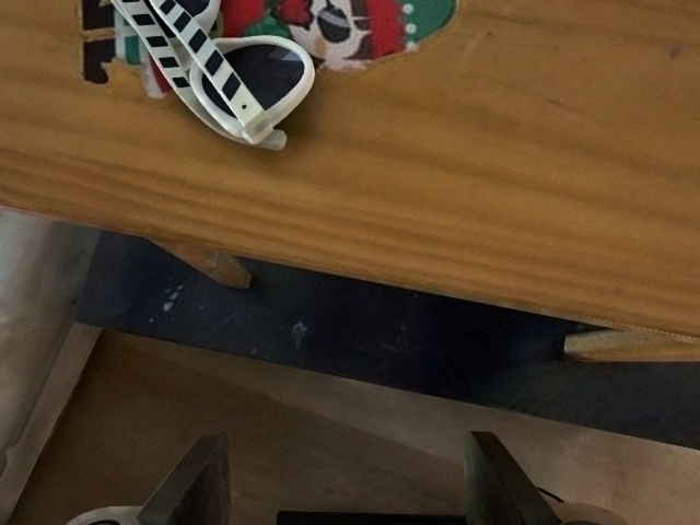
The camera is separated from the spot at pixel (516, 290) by 17.9 centimeters.
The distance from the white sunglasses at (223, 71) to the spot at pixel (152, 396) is 106.9 centimeters.
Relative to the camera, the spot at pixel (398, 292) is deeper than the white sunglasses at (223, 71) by 55.4 centimeters.
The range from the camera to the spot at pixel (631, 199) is 18.6 centimeters.
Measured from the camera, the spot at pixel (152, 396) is 107.3 centimeters away.
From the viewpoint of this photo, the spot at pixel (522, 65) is 19.8 centimeters away.
